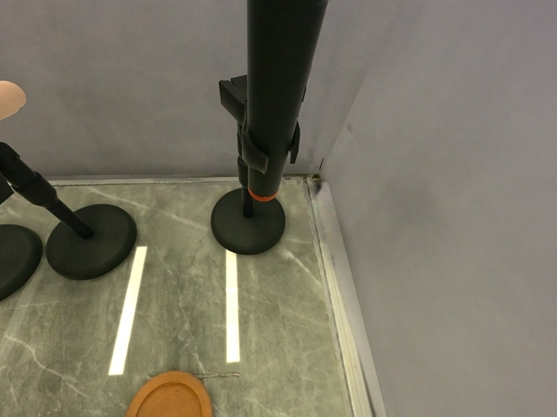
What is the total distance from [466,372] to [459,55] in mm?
238

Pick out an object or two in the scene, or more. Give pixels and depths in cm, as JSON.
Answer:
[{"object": "black microphone stand", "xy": [232, 230], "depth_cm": 36.9}]

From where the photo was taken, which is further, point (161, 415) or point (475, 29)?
point (161, 415)

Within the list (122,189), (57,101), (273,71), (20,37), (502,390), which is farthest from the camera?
(122,189)

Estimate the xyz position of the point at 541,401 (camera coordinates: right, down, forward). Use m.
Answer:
(0.145, 0.108, 0.152)

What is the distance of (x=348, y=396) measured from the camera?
0.311m

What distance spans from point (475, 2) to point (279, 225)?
294mm

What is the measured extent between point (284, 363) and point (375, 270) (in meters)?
0.158

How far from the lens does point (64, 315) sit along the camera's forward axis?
300mm

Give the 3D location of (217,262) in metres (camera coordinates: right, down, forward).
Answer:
(-0.090, 0.078, 0.360)

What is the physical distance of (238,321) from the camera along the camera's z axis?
0.322 meters

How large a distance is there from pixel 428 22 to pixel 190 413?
0.444 m

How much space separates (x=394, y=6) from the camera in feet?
0.899

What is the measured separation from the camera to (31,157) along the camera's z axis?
15.91 inches

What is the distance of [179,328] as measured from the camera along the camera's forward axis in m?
0.309

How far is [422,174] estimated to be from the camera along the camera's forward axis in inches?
9.49

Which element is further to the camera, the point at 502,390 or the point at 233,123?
the point at 233,123

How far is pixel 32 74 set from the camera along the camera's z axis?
0.288 metres
